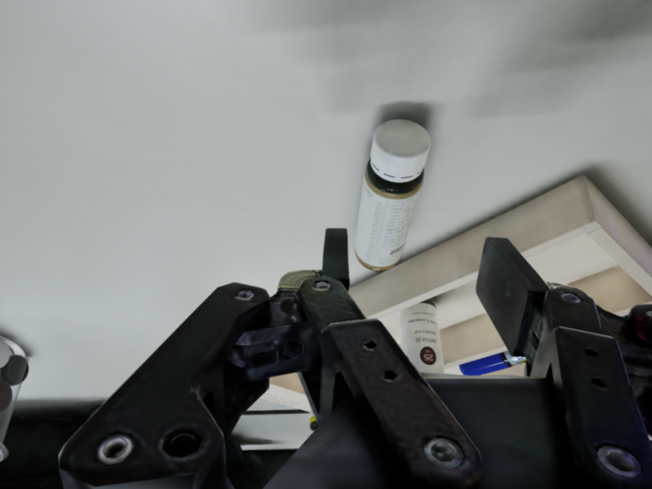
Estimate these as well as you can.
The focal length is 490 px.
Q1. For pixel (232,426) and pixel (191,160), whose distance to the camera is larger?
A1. pixel (191,160)

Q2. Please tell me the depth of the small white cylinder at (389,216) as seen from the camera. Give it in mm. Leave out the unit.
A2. 206

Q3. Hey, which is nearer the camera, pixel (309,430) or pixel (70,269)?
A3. pixel (70,269)

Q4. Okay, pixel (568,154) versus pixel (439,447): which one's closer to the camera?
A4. pixel (439,447)

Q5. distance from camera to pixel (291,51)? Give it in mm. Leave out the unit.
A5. 170

